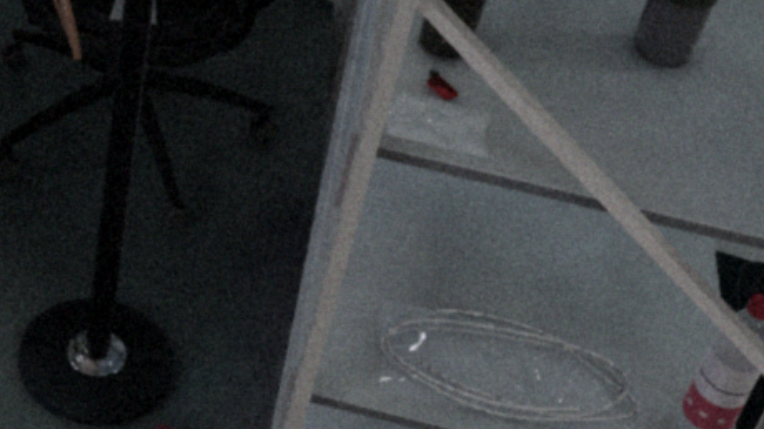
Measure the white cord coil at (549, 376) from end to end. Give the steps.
Physical span ≈ 37.2 cm
Edges: (381, 342), (642, 395)
Span in the image = √((642 − 381)² + (395 − 342)²) = 266 px
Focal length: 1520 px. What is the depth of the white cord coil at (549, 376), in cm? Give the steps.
Distance from the camera = focal length × physical span / span in the image = 1520 × 37.2 / 266 = 212.6 cm
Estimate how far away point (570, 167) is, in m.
1.729
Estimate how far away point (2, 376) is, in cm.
294.3
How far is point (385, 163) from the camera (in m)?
2.445
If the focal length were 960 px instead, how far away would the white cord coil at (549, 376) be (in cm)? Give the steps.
Distance from the camera = focal length × physical span / span in the image = 960 × 37.2 / 266 = 134.3 cm
